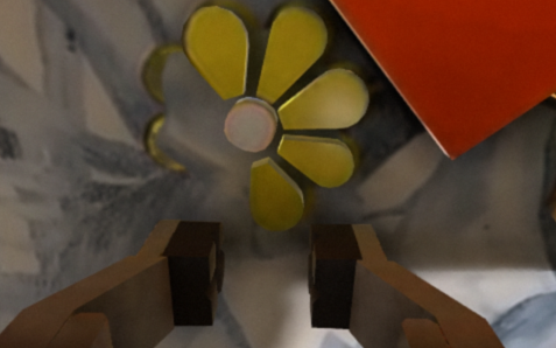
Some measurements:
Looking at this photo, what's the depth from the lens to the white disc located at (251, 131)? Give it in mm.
85
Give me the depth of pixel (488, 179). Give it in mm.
92
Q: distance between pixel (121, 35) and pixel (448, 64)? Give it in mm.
69
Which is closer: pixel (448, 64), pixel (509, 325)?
pixel (448, 64)
